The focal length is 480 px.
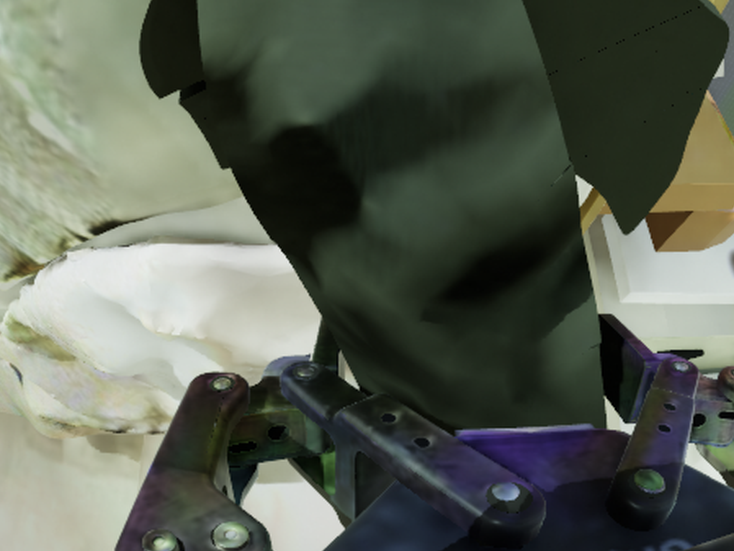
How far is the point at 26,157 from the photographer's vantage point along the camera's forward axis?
302mm

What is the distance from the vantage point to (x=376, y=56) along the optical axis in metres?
0.071

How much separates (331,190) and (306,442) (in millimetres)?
62

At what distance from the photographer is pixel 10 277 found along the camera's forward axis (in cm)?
50.5

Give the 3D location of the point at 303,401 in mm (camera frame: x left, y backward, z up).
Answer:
(13, -99, -27)

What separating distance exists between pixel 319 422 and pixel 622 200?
0.191 meters

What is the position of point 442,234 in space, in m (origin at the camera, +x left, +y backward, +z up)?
(-0.012, -0.075, 0.006)

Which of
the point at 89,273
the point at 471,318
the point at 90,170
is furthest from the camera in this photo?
the point at 89,273

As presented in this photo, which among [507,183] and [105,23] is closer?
[507,183]

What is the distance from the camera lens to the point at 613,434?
0.087 meters

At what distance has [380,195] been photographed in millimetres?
75

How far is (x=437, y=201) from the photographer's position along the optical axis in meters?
0.073

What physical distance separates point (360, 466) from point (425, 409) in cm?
2.4

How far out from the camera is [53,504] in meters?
1.433

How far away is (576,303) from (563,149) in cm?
4.2

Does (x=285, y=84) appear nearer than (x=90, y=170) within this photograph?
Yes

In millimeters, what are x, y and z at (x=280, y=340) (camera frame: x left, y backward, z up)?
(90, -494, -68)

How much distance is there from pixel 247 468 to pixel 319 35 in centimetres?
9.6

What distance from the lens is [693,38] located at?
0.464 feet

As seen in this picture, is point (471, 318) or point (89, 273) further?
point (89, 273)

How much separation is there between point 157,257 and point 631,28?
1.315 feet

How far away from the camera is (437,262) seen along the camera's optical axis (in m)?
0.078

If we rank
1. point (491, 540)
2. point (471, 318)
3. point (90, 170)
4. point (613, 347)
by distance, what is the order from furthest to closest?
point (90, 170)
point (613, 347)
point (471, 318)
point (491, 540)
